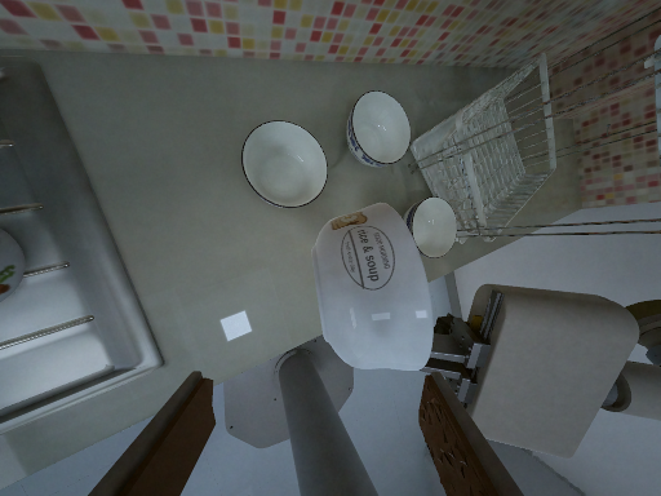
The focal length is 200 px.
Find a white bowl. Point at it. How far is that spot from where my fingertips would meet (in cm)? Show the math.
Where the fingertips would meet: pixel (316, 397), depth ≈ 8.1 cm
White bowl: pixel (363, 319), depth ≈ 11.6 cm
Ahead = object depth - fingertip depth = 11.6 - 8.1 = 3.5 cm
Right of the fingertips ≈ 2.5 cm
Down from the fingertips ≈ -1.9 cm
Straight-line distance = sqrt(ahead^2 + right^2 + down^2) = sqrt(3.5^2 + 2.5^2 + (-1.9)^2) = 4.7 cm
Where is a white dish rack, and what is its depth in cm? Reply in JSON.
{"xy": [475, 184], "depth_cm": 43.8}
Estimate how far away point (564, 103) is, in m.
0.76
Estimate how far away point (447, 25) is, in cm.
44.0
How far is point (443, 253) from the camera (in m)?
0.50
